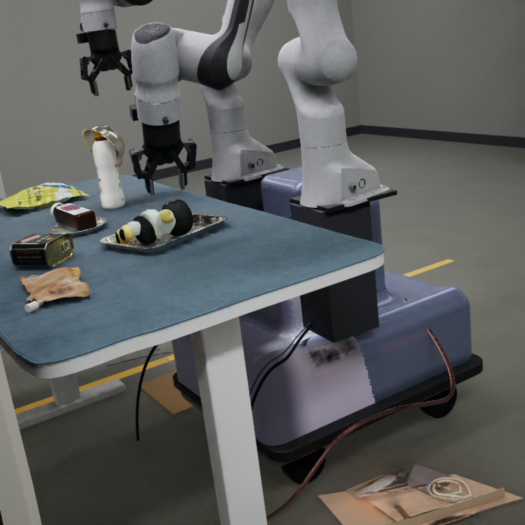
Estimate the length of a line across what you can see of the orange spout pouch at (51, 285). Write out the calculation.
Real size ≈ 10.0 cm
Opposite edges: (27, 291), (79, 280)
Size in the image = sqrt((79 - 27)^2 + (291 - 280)^2) = 53 px
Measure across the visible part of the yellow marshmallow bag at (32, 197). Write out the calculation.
Real size ≈ 20.9 cm
Opposite edges: (2, 205), (73, 187)
Size in the image = sqrt((73 - 2)^2 + (205 - 187)^2) = 73 px
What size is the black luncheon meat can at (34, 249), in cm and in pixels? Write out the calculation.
Real size ≈ 13.4 cm
Opposite edges: (9, 250), (73, 249)
Size in the image = sqrt((73 - 9)^2 + (250 - 249)^2) = 64 px
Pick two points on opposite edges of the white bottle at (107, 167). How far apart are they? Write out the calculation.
Real size ≈ 19.1 cm
Opposite edges: (102, 137), (114, 208)
Size in the image = sqrt((114 - 102)^2 + (208 - 137)^2) = 72 px
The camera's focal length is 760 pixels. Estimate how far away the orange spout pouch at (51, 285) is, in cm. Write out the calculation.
Depth = focal length * real size / size in the image = 760 * 10.0 / 53 = 143.4 cm
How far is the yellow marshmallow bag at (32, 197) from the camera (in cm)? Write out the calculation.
Depth = focal length * real size / size in the image = 760 * 20.9 / 73 = 217.6 cm
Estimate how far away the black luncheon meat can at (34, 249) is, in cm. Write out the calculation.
Depth = focal length * real size / size in the image = 760 * 13.4 / 64 = 159.1 cm
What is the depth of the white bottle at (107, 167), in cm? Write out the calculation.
Depth = focal length * real size / size in the image = 760 * 19.1 / 72 = 201.6 cm
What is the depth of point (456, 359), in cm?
215.3
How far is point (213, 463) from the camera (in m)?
1.451
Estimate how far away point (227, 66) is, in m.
1.449
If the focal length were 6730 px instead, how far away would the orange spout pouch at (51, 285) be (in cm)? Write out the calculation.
Depth = focal length * real size / size in the image = 6730 * 10.0 / 53 = 1269.8 cm
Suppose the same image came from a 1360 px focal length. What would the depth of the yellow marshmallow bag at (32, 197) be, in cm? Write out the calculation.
Depth = focal length * real size / size in the image = 1360 * 20.9 / 73 = 389.4 cm
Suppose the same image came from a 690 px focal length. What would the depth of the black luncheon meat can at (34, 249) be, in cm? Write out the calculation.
Depth = focal length * real size / size in the image = 690 * 13.4 / 64 = 144.5 cm
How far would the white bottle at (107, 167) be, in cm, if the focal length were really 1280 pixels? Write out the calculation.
Depth = focal length * real size / size in the image = 1280 * 19.1 / 72 = 339.6 cm
